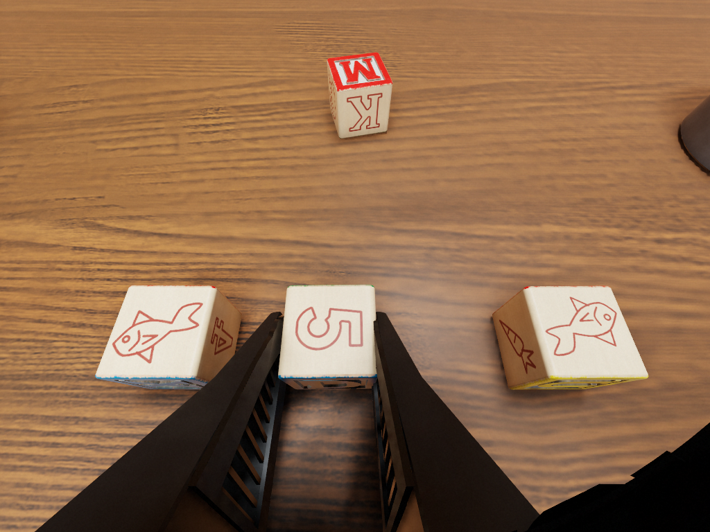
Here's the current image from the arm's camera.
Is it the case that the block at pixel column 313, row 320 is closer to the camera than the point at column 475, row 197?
yes
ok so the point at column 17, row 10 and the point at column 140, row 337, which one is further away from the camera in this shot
the point at column 17, row 10
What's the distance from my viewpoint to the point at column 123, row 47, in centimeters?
22.6 cm
